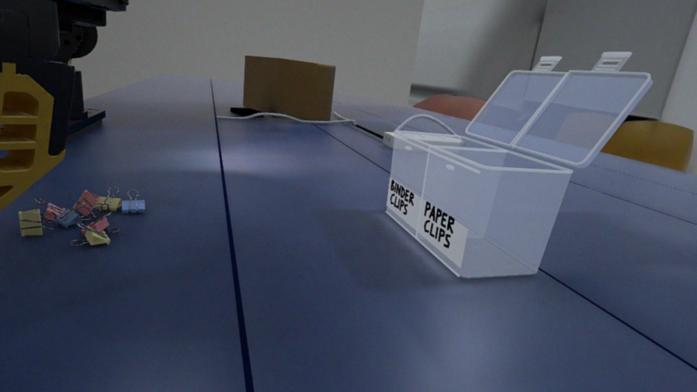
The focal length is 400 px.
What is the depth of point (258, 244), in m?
0.26
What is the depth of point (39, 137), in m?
0.15
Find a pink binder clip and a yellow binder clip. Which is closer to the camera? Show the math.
Pink binder clip: at (86, 209), depth ≈ 26.8 cm
Yellow binder clip: at (91, 237), depth ≈ 22.9 cm
Comparison: 22.9 < 26.8
Closer to the camera: yellow binder clip
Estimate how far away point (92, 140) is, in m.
0.48
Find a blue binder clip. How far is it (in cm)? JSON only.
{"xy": [71, 219], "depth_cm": 25.0}
